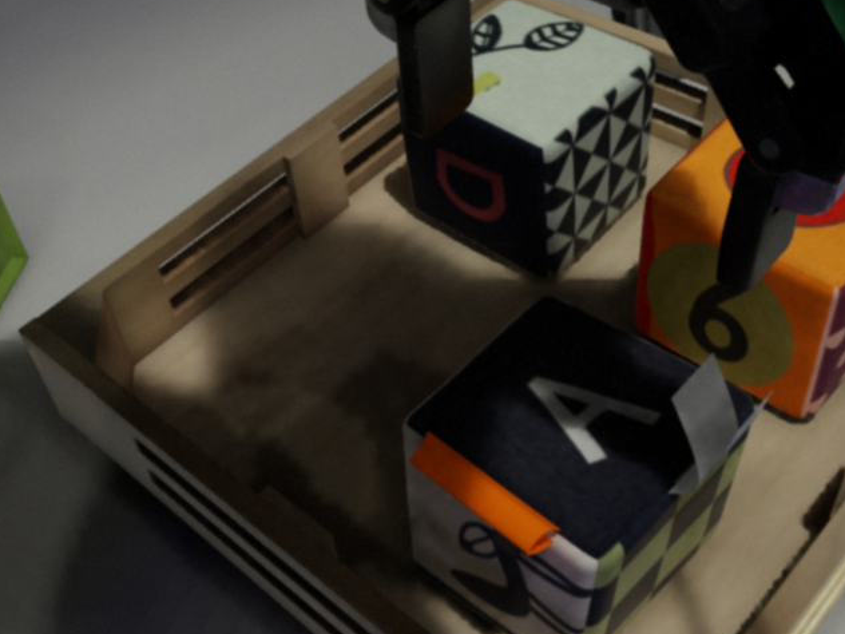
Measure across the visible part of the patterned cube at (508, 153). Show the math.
Actual size ≈ 10.3 cm
Edge pixels: (465, 236), (579, 22)
Apparent size = √((579 − 465)² + (236 − 22)²) = 242 px
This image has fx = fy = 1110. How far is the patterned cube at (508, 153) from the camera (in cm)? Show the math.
Depth = focal length × actual size / apparent size = 1110 × 10.3 / 242 = 47.2 cm
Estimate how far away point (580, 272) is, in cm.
48.2
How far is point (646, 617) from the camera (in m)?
0.371
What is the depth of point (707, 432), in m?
0.299
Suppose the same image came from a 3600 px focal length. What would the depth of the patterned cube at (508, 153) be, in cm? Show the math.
Depth = focal length × actual size / apparent size = 3600 × 10.3 / 242 = 153.2 cm
